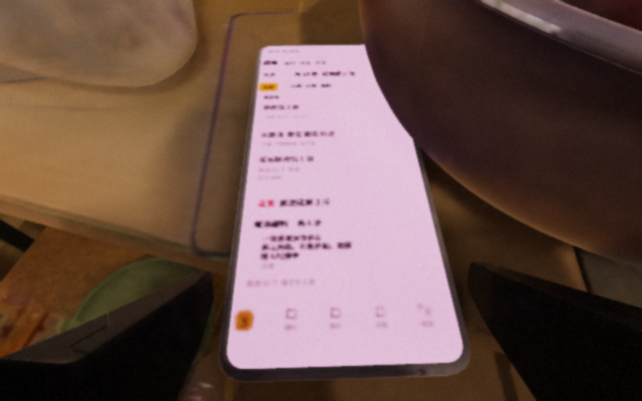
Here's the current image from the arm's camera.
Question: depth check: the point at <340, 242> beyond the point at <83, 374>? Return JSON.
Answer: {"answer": true}

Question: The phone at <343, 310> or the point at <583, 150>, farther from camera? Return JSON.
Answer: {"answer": "phone at <343, 310>"}

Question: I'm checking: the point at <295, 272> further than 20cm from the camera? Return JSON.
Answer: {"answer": false}

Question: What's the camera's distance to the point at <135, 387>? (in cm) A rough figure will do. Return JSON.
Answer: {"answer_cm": 7}

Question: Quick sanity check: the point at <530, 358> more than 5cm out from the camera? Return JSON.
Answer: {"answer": true}

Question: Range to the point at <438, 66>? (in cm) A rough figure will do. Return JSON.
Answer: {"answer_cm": 9}

